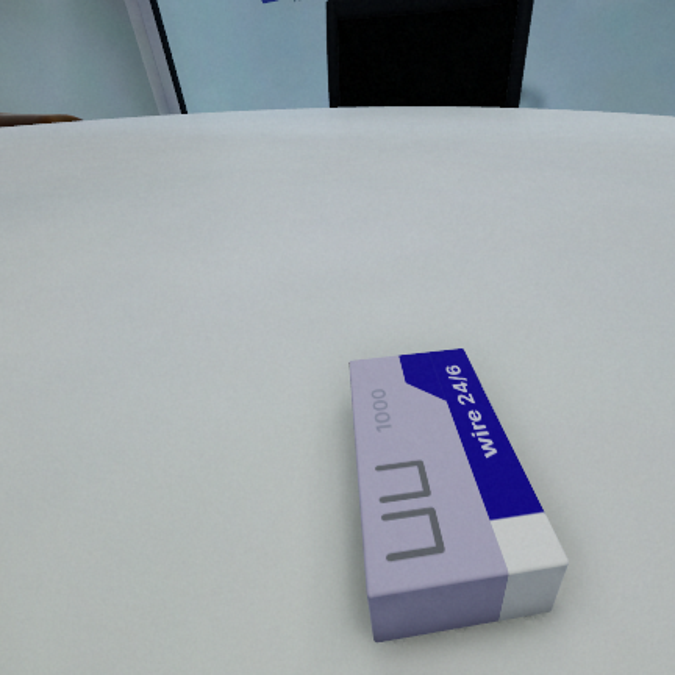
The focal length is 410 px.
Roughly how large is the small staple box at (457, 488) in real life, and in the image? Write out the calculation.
Physical span ≈ 5.1 cm
Edges: (442, 350), (472, 626)
Span in pixels = √((472 − 442)² + (626 − 350)²) = 278 px
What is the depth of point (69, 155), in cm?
46.6
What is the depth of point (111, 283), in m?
0.168
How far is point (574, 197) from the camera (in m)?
0.249
